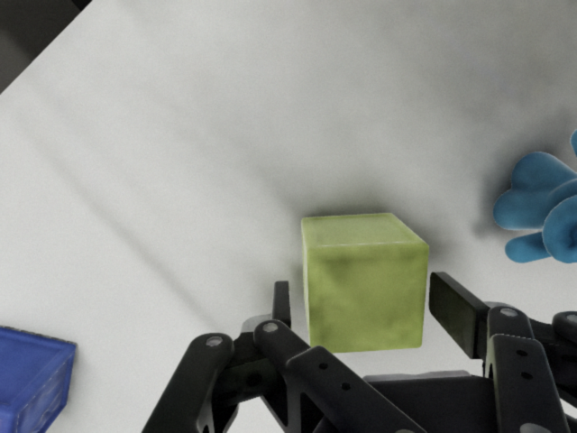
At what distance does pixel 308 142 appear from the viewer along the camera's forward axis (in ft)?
0.600

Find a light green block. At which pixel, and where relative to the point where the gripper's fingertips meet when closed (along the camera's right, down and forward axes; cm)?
[342, 304], offset (-1.0, 0.5, -1.5)

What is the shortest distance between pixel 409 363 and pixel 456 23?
0.209 metres

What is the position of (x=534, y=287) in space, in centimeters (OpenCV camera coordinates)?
(16.0, 4.6, 21.1)

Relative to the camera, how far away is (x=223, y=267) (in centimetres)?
20.2

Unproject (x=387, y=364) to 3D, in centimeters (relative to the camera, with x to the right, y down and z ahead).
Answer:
(6.9, 10.3, 22.5)

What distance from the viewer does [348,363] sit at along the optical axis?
8.81 inches

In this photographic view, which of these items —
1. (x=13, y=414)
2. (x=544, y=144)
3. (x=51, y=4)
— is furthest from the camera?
(x=51, y=4)

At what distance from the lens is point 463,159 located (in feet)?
0.614

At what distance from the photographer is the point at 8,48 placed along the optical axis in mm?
713

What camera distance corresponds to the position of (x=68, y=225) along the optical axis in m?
0.193

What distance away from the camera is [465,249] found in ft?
0.664

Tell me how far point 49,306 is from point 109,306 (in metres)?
0.038

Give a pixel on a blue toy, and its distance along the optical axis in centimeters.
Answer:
(548, 185), 16.8 centimeters

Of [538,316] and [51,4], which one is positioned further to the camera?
[51,4]

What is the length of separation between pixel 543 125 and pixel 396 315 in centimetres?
13.8

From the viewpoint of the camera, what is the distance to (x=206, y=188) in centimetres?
18.9

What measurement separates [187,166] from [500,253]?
0.654 ft

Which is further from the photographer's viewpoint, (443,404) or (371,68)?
(371,68)
